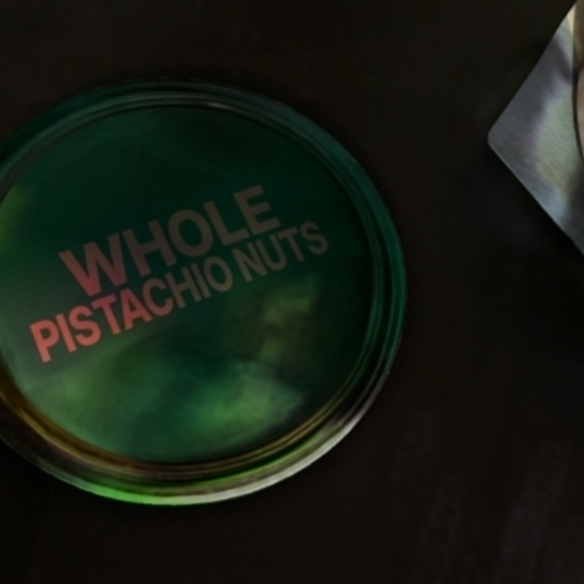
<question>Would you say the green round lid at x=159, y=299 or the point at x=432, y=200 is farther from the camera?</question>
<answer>The point at x=432, y=200.</answer>
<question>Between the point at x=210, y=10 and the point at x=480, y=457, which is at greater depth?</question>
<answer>The point at x=210, y=10.</answer>
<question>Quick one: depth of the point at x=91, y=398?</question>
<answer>7.2 cm.</answer>
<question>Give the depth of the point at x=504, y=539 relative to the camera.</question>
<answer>7.9 cm.</answer>
